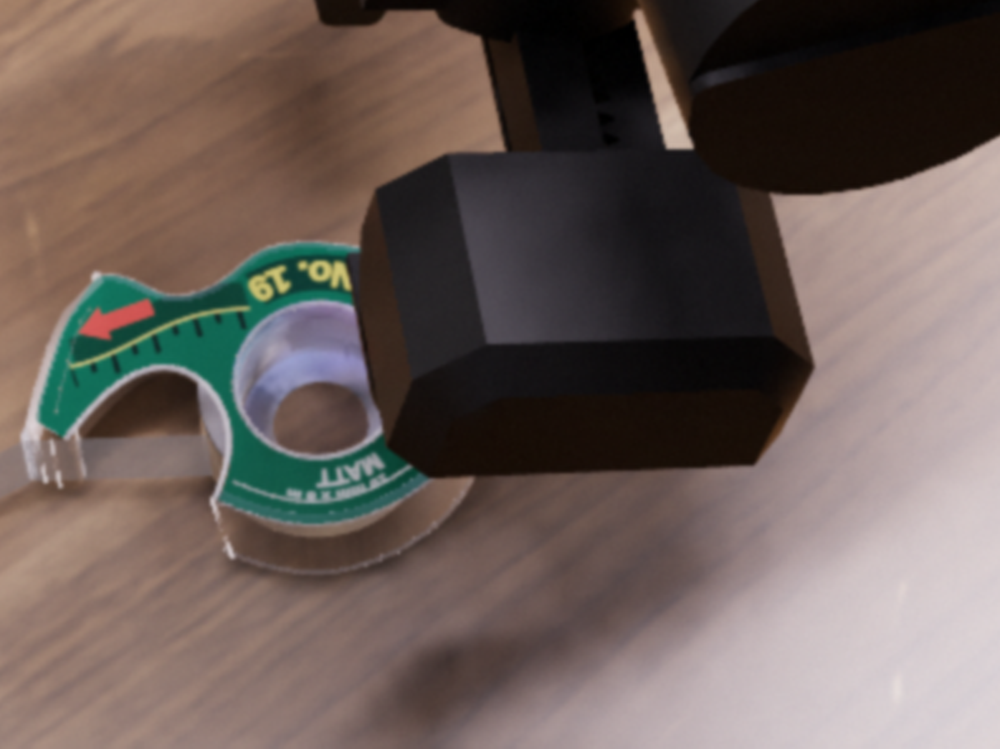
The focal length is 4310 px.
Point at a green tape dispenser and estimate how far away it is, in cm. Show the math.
Location: (289, 287)
Edges: (220, 279), (265, 569)
Size in pixels = √((265 - 220)² + (569 - 279)²) = 293 px
Physical size ≈ 5.3 cm
Distance from the camera = focal length · physical size / size in pixels = 4310 · 5.3 / 293 = 78.0 cm
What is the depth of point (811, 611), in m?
0.78
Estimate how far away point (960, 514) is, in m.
0.79
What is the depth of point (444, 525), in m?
0.79
